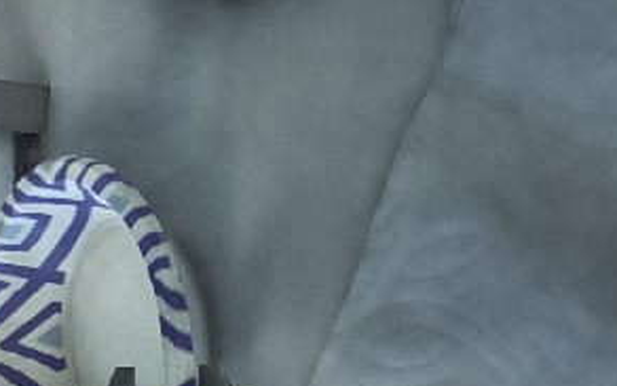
What distance is the spot at 569,184 from the camera at? Answer in cm. Round it. Format: JSON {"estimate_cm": 15}
What distance is the spot at 68,327 from the camera at? Answer in cm. Round it. Format: JSON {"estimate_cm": 28}
What distance is the spot at 123,193 from the camera at? Answer in cm. Round it. Format: JSON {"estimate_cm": 20}
What distance is the spot at 258,95 from the camera at? Answer in cm. Round it. Format: JSON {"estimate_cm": 21}
What distance is the spot at 381,119 from the camera at? Answer in cm. Round it. Format: JSON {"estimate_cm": 18}
What distance is the spot at 102,74 from the camera at? Answer in cm. Round it. Format: JSON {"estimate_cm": 27}
